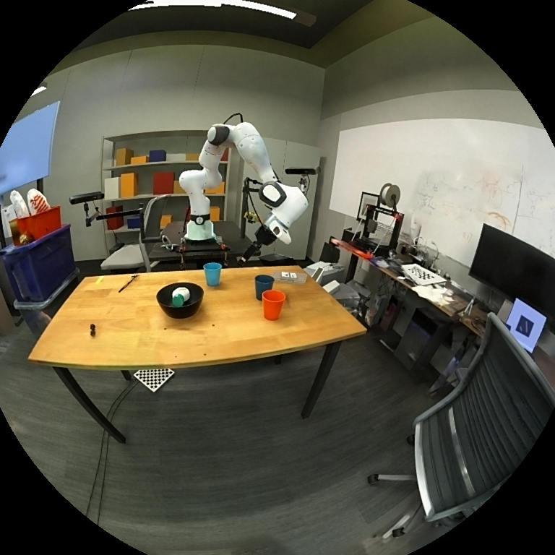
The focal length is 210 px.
Say whether the filament printer at (370, 244) sits closer to the lens than the light blue cup at (212, 270) does.
no
What is the depth value of the chequered sheet at (435, 280)? Use millimeters.
1079
the spot at pixel (241, 483) or the chair at (450, 426) nearer to camera
chair at (450, 426)
Farther one, the spot at pixel (246, 329) or the spot at pixel (298, 389)?
spot at pixel (298, 389)
